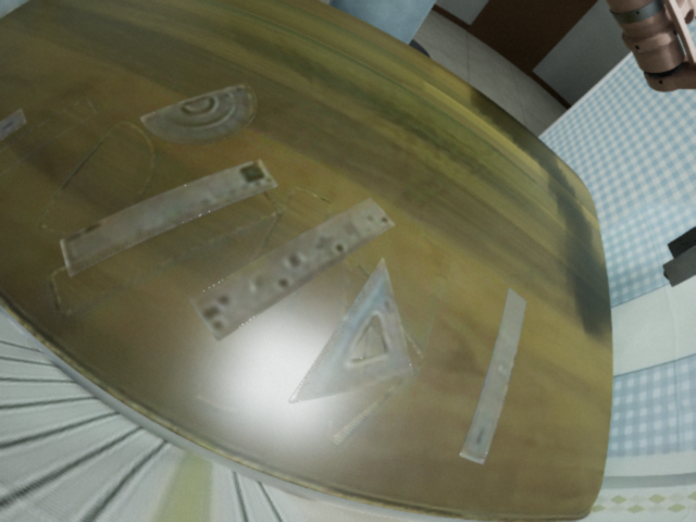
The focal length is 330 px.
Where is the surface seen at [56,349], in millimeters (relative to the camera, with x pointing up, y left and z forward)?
(-52, 170, 133)

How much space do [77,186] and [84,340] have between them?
110mm

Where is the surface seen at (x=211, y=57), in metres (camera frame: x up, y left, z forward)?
(0.206, 0.138, 0.268)

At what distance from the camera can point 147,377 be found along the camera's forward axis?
0.15 meters

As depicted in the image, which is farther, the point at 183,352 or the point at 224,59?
the point at 224,59

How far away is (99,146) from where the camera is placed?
19.0 centimetres

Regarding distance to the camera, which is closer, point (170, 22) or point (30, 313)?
point (30, 313)

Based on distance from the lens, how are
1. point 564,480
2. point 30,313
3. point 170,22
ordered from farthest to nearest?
1. point 170,22
2. point 564,480
3. point 30,313

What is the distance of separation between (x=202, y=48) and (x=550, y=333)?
465 mm

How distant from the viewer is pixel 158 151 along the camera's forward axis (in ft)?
0.68

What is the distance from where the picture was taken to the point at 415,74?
389 mm

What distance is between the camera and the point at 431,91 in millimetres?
382

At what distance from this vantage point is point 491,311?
0.26 meters

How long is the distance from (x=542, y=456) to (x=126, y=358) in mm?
333

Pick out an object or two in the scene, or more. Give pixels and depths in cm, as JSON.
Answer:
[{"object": "clear straight ruler", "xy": [106, 230], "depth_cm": 17.0}, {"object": "clear half circle protractor", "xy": [210, 113], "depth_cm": 23.6}, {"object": "clear triangle ruler", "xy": [377, 369], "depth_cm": 20.4}]

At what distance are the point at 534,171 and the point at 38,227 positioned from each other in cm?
55.1

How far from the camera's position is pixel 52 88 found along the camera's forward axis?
0.19m

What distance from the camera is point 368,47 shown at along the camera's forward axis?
1.237ft
